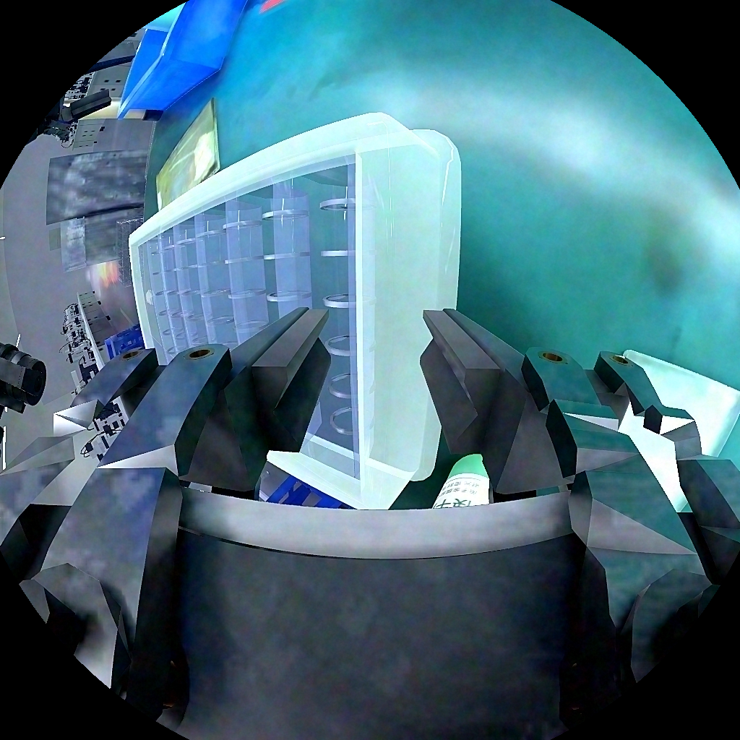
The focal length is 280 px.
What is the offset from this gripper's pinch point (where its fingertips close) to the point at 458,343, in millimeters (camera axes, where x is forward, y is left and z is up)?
(-40, -19, -6)

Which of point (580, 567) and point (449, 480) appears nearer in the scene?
point (580, 567)

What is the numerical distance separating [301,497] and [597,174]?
6.226 feet

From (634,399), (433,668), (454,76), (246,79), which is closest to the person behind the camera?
(433,668)

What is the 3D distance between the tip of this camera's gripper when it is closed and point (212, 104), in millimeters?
287

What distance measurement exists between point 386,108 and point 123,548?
0.590 ft

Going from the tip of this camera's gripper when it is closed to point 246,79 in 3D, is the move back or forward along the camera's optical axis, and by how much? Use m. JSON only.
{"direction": "forward", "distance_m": 0.026}

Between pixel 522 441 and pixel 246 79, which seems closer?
pixel 522 441

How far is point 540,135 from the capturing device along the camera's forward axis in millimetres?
78

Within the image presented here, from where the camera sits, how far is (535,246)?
101 millimetres

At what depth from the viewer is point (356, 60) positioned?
96mm

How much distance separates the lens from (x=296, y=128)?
0.438ft

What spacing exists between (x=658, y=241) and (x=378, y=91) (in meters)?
0.158

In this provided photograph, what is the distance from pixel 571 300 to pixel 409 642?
13.3 centimetres

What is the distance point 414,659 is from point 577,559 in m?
0.015

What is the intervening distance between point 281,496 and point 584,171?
1549mm

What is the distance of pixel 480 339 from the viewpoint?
67 mm

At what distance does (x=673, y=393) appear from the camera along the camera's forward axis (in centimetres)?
7.9

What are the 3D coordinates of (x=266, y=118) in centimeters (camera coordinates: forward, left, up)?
(14.0, 7.6, 18.4)

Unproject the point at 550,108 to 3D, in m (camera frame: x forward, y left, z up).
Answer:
(0.069, -0.081, 0.117)

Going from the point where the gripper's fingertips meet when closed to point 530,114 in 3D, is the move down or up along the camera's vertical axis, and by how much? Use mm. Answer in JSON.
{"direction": "up", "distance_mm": 102}

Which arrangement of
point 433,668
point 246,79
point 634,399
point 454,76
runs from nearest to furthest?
point 433,668 < point 634,399 < point 454,76 < point 246,79

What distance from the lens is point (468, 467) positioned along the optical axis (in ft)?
0.458

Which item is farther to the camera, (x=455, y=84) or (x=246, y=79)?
(x=246, y=79)

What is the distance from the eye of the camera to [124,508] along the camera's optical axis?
1.4cm

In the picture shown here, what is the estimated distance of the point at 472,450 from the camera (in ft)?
0.200

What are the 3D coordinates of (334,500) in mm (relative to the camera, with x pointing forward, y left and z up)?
(1370, 183, -682)
